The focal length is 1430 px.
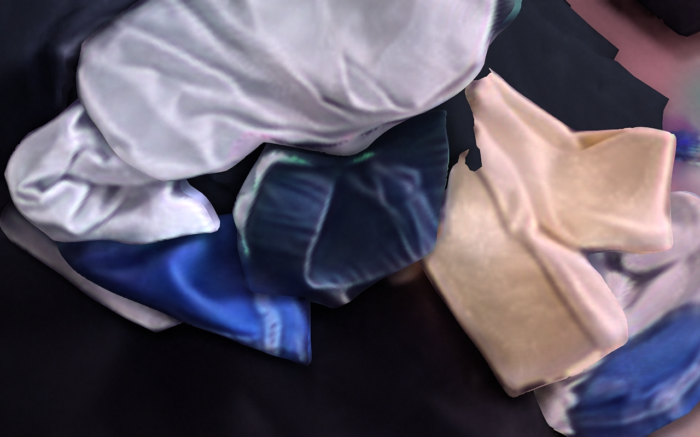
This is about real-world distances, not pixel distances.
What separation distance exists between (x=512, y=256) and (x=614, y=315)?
56mm

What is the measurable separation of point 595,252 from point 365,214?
0.138 meters

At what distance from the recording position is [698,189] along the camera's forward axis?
0.862 metres

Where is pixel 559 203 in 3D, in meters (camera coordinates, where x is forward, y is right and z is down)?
(0.708, 0.104, -0.007)

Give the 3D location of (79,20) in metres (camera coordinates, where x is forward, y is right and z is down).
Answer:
(0.623, -0.118, -0.086)

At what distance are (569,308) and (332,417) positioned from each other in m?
0.119

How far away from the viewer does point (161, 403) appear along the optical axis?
0.636 m

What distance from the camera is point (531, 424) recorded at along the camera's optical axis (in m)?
0.684

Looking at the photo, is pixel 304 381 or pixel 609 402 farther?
pixel 609 402

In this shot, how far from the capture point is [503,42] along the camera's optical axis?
82.6cm

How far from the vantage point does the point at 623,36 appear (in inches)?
38.39

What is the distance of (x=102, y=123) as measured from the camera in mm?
612

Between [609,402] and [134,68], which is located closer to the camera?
[134,68]

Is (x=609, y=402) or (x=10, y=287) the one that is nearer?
(x=10, y=287)

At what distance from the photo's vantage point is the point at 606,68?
88.9 centimetres

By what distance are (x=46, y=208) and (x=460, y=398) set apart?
0.219 meters

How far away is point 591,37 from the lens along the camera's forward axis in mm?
948
